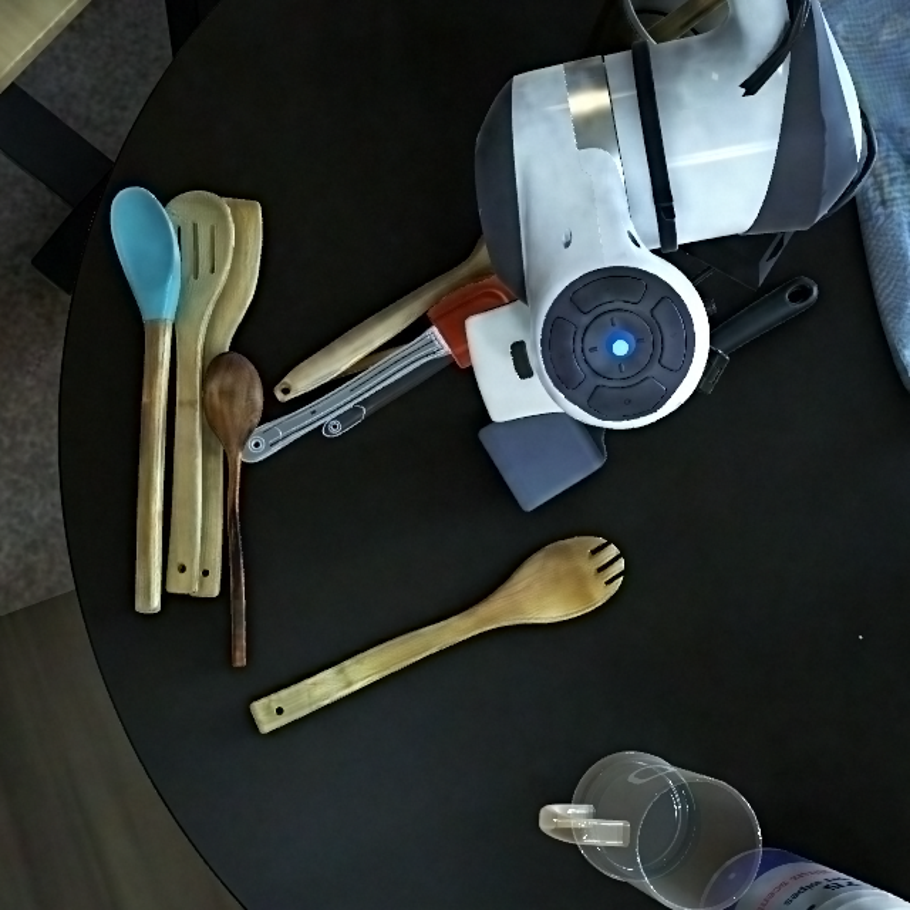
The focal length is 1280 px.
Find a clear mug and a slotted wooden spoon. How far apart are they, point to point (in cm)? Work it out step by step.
Clear mug: pixel (670, 855), depth ≈ 93.5 cm
Slotted wooden spoon: pixel (186, 539), depth ≈ 91.6 cm
Offset in the image plane ≈ 42.1 cm
Depth offset = 93.5 − 91.6 = 1.9 cm
Straight-line distance = √(offset in the image plane² + depth offset²) = √(42.1² + 1.9²) = 42.1 cm
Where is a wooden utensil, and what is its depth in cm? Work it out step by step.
Pixel: (572, 592)
Edges: (260, 732), (619, 552)
Apparent size = √((619 − 260)² + (732 − 552)²) = 402 px
Actual size ≈ 29.8 cm
Distance from the camera = focal length × actual size ÷ apparent size = 1280 × 29.8 ÷ 402 = 94.9 cm
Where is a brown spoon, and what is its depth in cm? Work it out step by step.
Pixel: (233, 390)
Edges: (232, 351), (232, 662)
Apparent size = 662 − 351 = 311 px
Actual size ≈ 22.6 cm
Distance from the camera = focal length × actual size ÷ apparent size = 1280 × 22.6 ÷ 311 = 93.0 cm
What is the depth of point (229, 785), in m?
0.912
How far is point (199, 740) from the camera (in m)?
0.913
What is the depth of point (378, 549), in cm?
95.3
